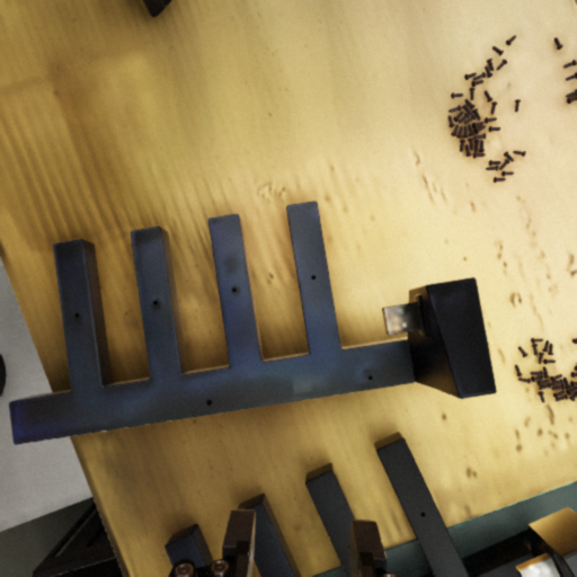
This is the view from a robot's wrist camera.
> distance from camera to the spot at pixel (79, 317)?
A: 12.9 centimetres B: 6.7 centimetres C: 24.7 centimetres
C
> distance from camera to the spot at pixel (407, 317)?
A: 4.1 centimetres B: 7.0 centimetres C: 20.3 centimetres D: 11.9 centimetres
C
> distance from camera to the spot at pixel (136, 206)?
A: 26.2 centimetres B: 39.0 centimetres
A
